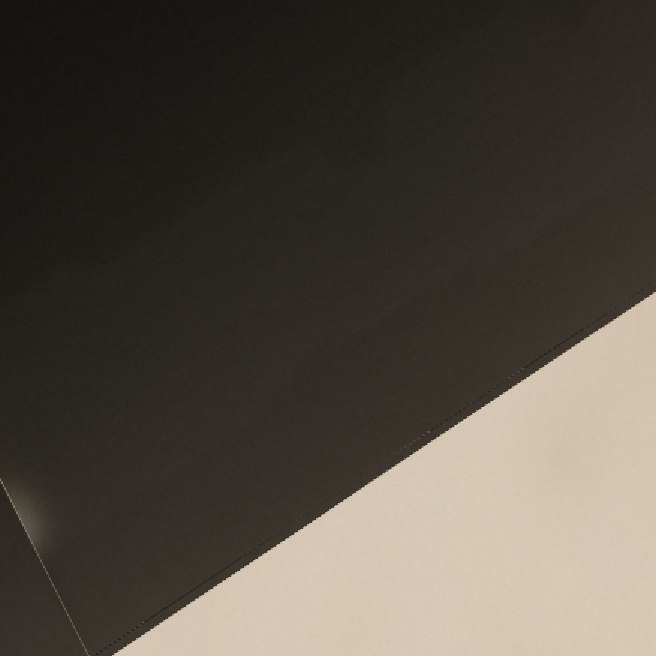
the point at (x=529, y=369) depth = 510 cm
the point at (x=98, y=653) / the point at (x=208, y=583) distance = 25 cm
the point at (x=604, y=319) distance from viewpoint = 513 cm
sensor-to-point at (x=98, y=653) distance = 490 cm
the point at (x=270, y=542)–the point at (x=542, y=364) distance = 64 cm
